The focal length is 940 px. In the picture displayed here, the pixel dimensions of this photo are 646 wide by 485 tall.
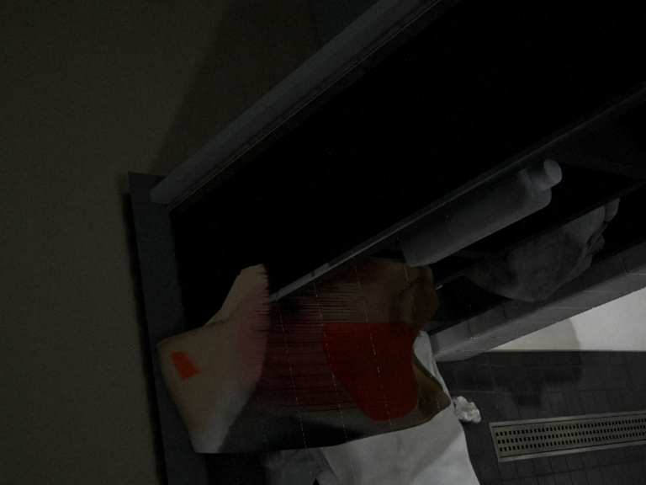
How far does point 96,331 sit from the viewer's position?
4.319 ft

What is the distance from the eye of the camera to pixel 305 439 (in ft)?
3.964

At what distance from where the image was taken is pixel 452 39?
1006mm

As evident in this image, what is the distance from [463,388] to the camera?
167.9 centimetres

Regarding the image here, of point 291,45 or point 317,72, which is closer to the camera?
point 317,72

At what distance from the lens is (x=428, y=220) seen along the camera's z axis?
103.3 cm

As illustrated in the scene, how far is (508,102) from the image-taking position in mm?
944

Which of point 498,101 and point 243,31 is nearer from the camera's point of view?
point 498,101

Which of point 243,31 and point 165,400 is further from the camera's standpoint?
point 243,31

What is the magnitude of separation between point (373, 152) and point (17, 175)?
1.807 ft

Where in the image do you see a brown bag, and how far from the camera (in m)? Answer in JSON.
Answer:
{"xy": [216, 362], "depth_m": 1.238}

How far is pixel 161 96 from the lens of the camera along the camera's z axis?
1.568 m

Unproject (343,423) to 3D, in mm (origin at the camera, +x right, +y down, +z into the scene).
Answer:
(26, 229, 1181)

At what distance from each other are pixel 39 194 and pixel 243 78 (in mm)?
510

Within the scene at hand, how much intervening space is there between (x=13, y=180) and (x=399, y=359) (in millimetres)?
606

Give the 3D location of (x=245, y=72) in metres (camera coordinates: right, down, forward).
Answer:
(-0.143, -0.312, 1.723)

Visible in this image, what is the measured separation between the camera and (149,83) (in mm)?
1561

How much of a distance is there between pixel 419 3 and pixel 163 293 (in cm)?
56.7
